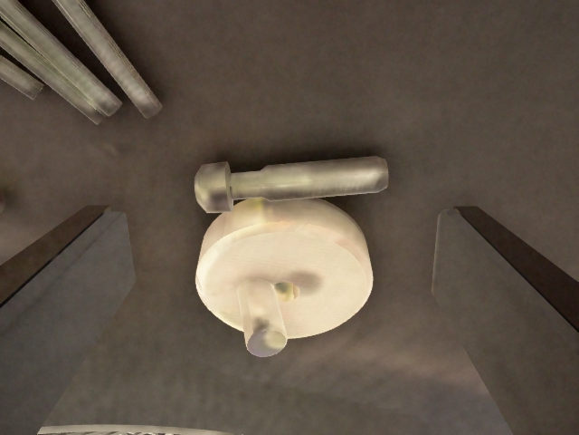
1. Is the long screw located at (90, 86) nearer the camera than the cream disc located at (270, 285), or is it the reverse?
The long screw.
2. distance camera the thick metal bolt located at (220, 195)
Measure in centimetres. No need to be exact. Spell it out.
Eight centimetres.
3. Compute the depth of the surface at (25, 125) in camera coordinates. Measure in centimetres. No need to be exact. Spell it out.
Eight centimetres.
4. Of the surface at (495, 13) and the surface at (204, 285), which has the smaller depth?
The surface at (495, 13).
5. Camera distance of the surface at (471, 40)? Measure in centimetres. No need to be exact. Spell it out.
Seven centimetres.
